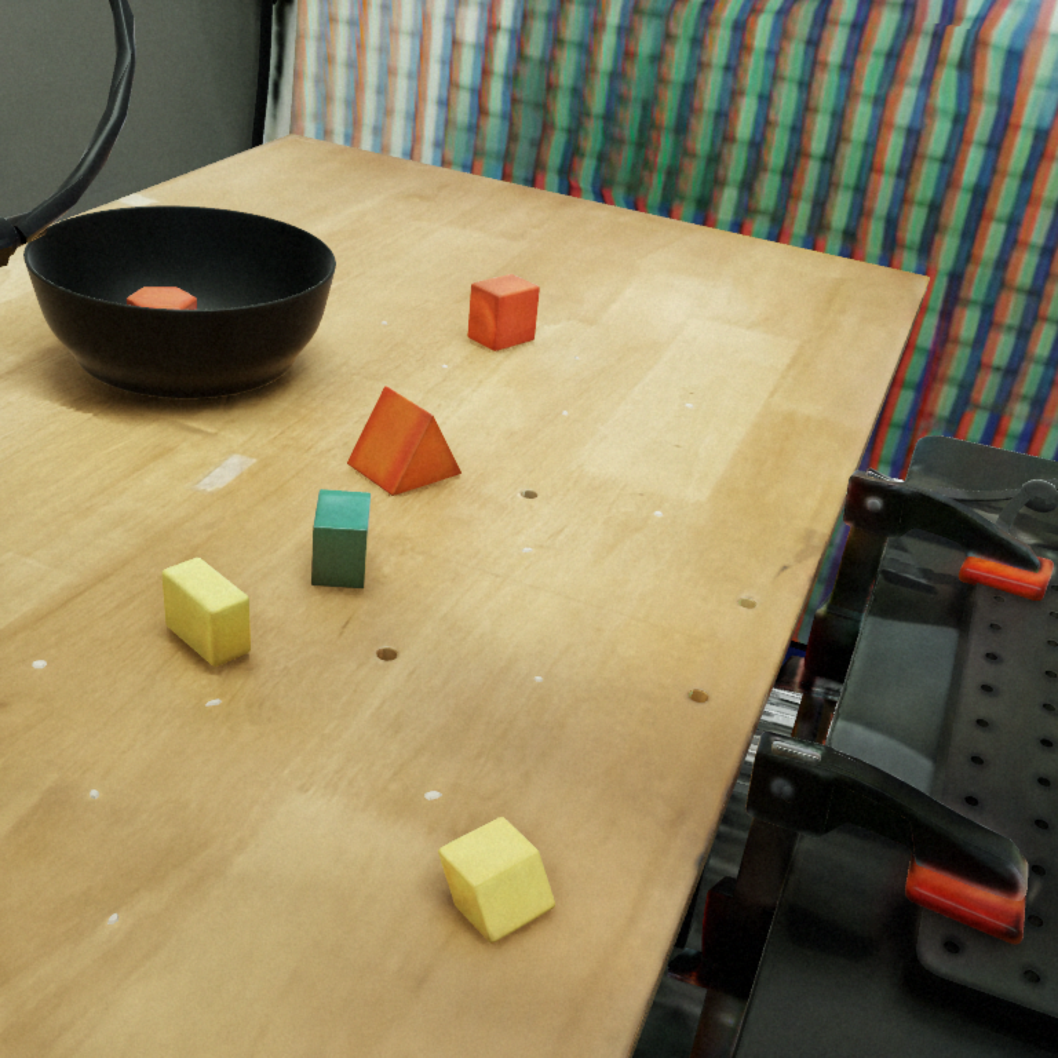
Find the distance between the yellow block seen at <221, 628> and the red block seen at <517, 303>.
The distance is about 14.8 inches.
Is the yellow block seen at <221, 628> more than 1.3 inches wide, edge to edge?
yes
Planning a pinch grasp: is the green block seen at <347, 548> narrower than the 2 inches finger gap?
yes
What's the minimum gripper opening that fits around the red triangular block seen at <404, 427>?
Looks like 2.0 inches.
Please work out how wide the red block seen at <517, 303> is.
About 1.7 inches, judging by the image.
